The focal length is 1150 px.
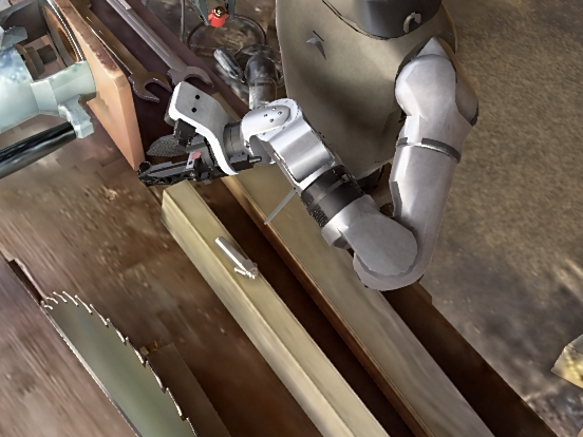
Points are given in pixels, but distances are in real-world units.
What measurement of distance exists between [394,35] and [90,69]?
342mm

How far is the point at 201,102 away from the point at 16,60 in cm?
21.4

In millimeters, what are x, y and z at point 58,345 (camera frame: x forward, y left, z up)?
(1206, 245, -134)

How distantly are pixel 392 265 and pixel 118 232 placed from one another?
33.2cm

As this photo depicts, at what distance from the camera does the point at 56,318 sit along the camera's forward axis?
121.1 cm

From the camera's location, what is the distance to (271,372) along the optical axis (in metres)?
1.223

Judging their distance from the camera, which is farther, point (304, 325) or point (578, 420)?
point (578, 420)

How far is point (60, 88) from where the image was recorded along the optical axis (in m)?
1.282

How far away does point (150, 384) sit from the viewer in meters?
1.060

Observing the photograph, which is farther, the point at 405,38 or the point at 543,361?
the point at 543,361

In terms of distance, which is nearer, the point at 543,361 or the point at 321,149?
the point at 321,149

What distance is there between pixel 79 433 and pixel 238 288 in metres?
0.219

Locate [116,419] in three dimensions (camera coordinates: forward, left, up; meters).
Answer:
(1.165, 0.177, -0.204)

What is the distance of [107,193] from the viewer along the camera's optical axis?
1334mm

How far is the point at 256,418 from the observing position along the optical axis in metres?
1.188

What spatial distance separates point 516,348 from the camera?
2.317 meters

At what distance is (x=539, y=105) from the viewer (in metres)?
2.741
